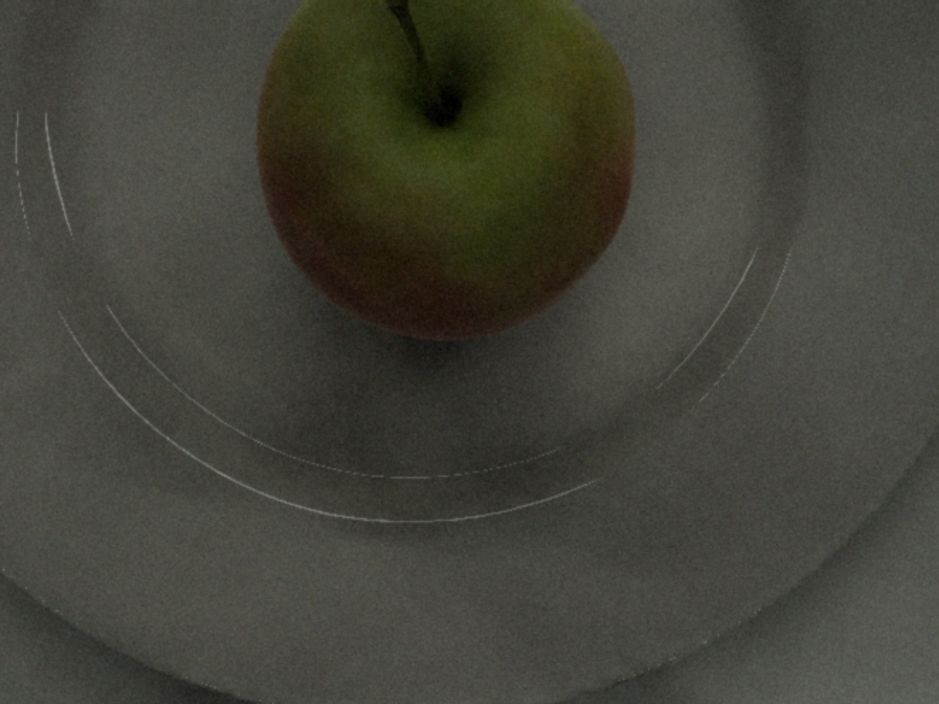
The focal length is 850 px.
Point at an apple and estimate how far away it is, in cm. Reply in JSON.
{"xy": [404, 172], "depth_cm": 12.6}
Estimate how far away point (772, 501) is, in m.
0.174
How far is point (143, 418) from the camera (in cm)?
18.3
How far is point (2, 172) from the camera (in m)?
0.185
